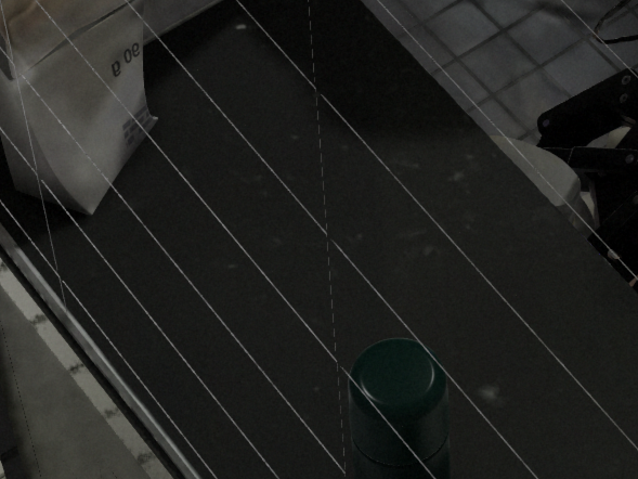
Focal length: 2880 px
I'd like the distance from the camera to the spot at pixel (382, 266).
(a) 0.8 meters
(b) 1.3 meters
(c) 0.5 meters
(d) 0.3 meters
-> (b) 1.3 meters
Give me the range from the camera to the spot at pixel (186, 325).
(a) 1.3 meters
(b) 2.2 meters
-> (a) 1.3 meters
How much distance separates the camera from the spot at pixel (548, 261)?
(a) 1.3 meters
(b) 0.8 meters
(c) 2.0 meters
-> (a) 1.3 meters
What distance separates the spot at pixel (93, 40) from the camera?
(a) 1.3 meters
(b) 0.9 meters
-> (a) 1.3 meters
